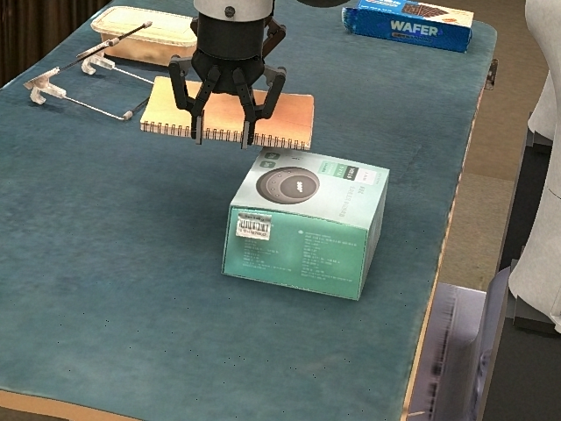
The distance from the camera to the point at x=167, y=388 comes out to 1.16 m.
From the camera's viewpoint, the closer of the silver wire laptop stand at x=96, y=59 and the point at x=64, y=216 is the point at x=64, y=216.
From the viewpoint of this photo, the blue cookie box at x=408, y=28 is 2.11 m away.
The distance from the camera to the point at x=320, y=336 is 1.27 m.
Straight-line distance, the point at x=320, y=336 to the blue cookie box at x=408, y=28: 0.98 m.
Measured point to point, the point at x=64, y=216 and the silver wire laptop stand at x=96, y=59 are 0.46 m apart.
